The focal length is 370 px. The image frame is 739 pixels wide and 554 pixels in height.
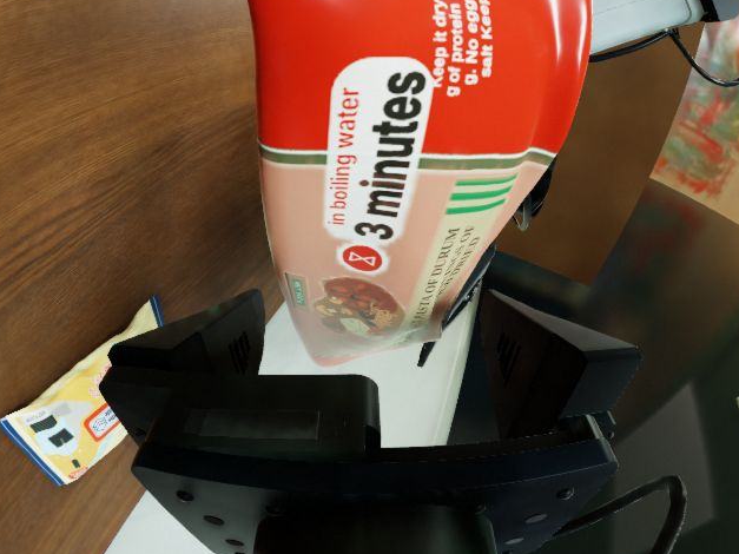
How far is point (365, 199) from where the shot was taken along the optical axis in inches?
3.93

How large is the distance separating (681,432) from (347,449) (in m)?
0.987

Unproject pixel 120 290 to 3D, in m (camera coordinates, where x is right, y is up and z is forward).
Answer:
(-0.247, -0.015, 0.312)

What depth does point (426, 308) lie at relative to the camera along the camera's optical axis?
0.456ft

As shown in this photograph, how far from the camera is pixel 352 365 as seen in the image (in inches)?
25.71

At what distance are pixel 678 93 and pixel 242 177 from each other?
893mm

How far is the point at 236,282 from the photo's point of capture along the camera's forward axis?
1.763ft

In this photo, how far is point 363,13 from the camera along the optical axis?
59 mm

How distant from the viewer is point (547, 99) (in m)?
0.087

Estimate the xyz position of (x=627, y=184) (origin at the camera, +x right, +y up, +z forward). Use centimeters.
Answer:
(61.9, 21.7, 72.2)

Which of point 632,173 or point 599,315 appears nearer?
point 632,173

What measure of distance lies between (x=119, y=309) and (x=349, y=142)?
0.347m

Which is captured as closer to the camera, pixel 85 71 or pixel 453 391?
pixel 85 71

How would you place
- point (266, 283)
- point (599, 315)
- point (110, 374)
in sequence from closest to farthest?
point (110, 374) → point (266, 283) → point (599, 315)

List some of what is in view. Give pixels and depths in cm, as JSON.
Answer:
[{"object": "food packet", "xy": [364, 90], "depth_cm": 7.2}]

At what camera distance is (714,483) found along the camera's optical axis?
0.495m

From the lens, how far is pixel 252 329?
0.141m

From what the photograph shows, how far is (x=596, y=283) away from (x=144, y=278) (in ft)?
3.763
